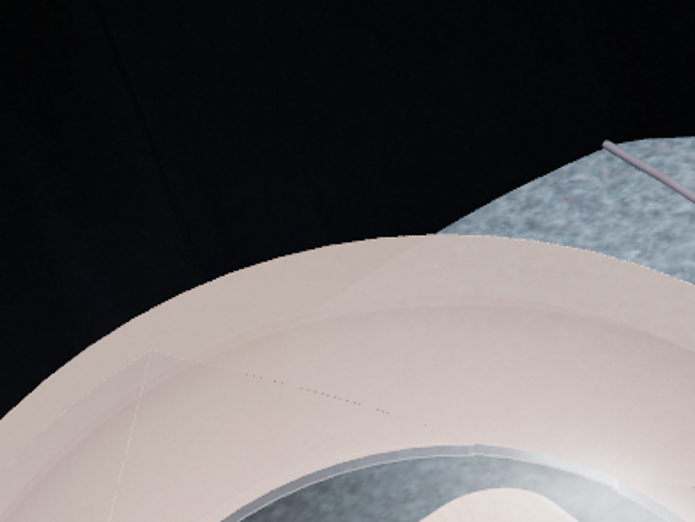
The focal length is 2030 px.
Give me the depth of the point at [82, 25]. Answer in feet.
=> about 4.2 ft
What's the distance between the point at [114, 230] and the point at [220, 184] (feet)?
=> about 0.7 ft
Which is the more distant of the point at [653, 130] and the point at [114, 230]?
=> the point at [653, 130]
does the point at [220, 184] sit further than 3 ft away from the lens
=> yes
Depth of the point at [296, 96] from the viewer (feet)?
=> about 5.1 ft
